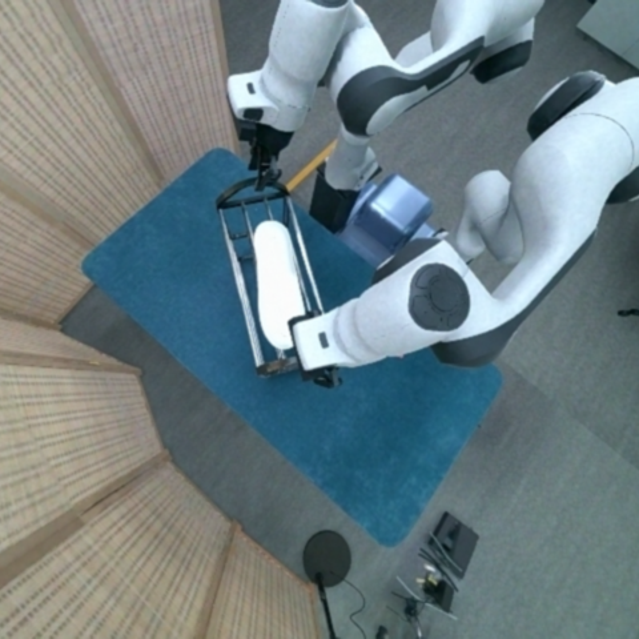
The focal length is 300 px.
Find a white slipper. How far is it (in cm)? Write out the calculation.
Location: (284, 302)
Edges: (276, 221), (283, 348)
Span in pixels = √((283 - 276)² + (348 - 221)²) = 127 px
Physical span ≈ 27.6 cm
Distance from the camera = focal length × physical span / span in pixels = 300 × 27.6 / 127 = 65.2 cm
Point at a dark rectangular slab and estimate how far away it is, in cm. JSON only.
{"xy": [449, 533], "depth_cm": 157.7}
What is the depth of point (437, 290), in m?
0.284
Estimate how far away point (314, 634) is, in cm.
117.9
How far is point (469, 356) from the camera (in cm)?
35.7
